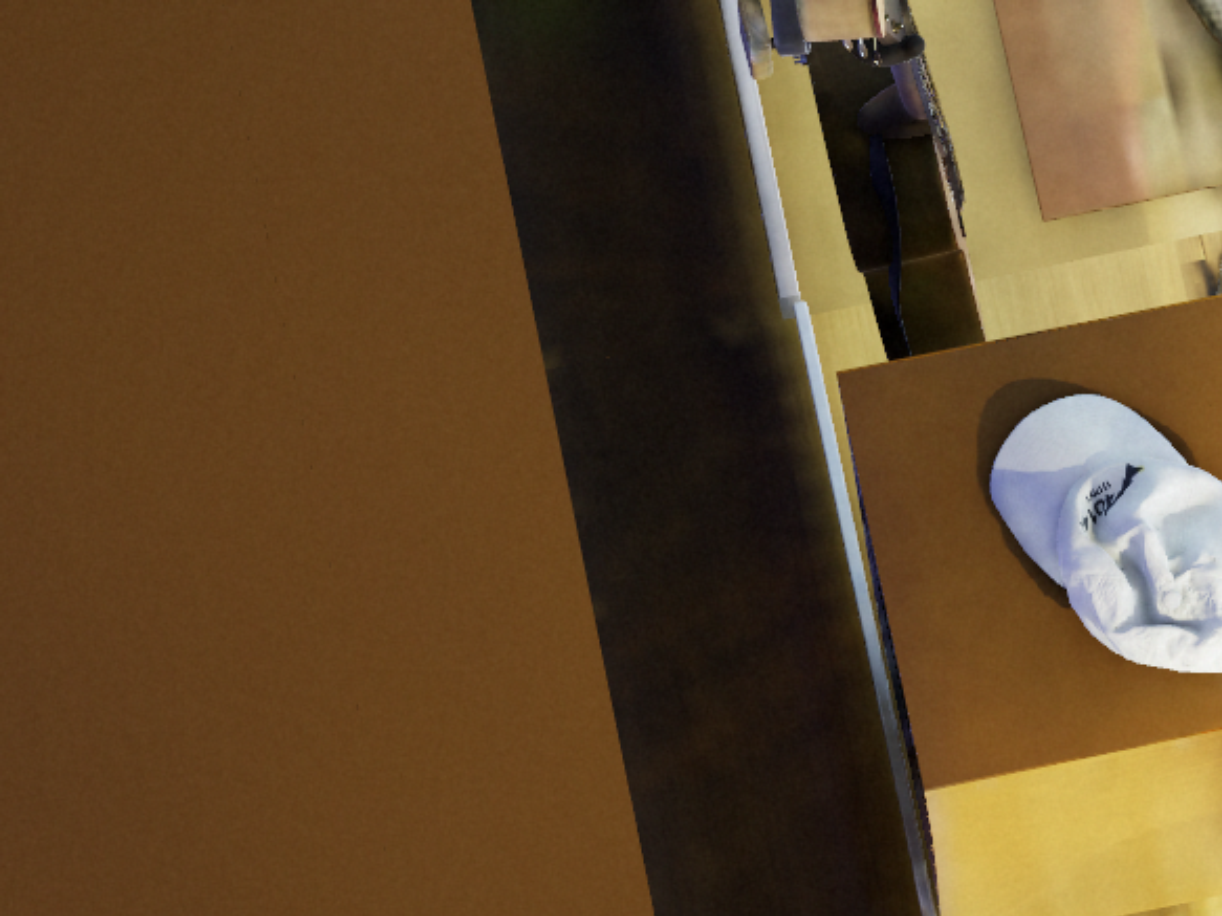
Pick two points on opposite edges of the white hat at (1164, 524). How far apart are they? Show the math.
Real size: about 16.2 cm
Endpoints: (1069, 601), (1219, 481)
Apparent size = sqrt((1219 - 1069)^2 + (601 - 481)^2) = 192 px
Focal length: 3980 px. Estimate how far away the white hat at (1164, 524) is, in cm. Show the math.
Depth = focal length * real size / apparent size = 3980 * 16.2 / 192 = 335.8 cm
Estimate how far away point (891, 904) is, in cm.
478.3
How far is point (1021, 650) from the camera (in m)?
3.335
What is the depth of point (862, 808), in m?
4.802
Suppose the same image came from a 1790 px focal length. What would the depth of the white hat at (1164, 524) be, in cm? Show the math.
Depth = focal length * real size / apparent size = 1790 * 16.2 / 192 = 151.0 cm
